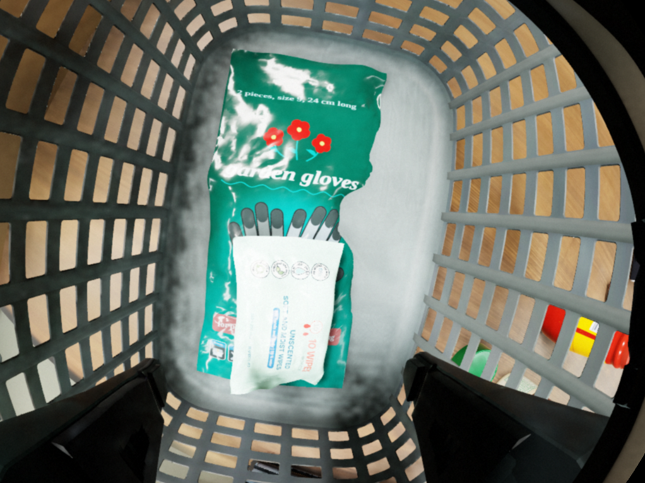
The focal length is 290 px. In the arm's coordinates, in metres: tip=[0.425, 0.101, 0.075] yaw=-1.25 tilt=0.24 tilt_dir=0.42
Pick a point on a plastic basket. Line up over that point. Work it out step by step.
Plastic basket: pixel (389, 212)
Going straight down, the gripper lands at: (287, 297)
Gap right in the image ≈ 0.088 m
Gap up in the image ≈ 0.061 m
Image right, in the arm's axes = (cos(yaw), sin(yaw)) = (cos(-1.25), sin(-1.25)) = (0.315, -0.949)
Image up, in the arm's axes = (-sin(yaw), cos(yaw)) = (0.949, 0.315)
Move = gap right * image right + gap up * image up = 0.088 * (0.315, -0.949) + 0.061 * (0.949, 0.315) = (0.086, -0.064) m
Goal = tip + move = (0.425, 0.101) + (0.086, -0.064) = (0.511, 0.037) m
Length of the move = sqrt(0.086^2 + (-0.064)^2) = 0.107 m
Lined up before the move (within 0.02 m)? 0.107 >= 0.02, so no
